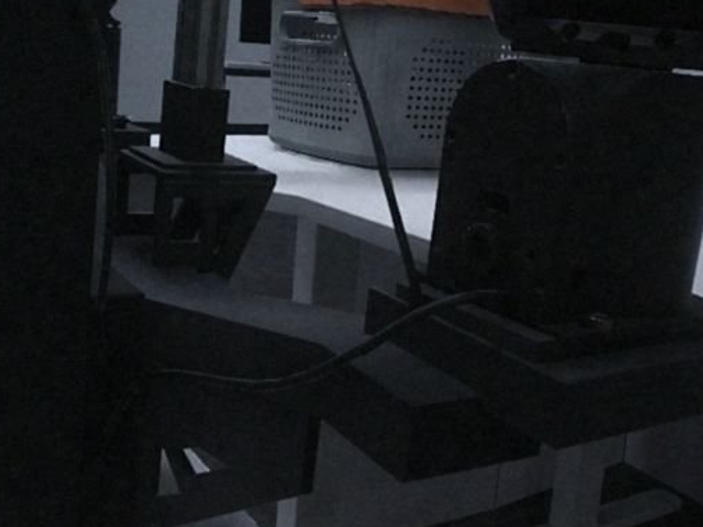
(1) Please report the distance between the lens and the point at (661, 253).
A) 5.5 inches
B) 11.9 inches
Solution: B) 11.9 inches
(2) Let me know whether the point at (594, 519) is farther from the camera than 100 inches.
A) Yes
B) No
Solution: B) No
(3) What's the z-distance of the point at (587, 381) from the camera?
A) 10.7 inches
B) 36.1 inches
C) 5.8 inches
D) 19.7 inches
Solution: A) 10.7 inches
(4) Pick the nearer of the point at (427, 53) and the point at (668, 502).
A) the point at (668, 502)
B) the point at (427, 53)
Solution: B) the point at (427, 53)
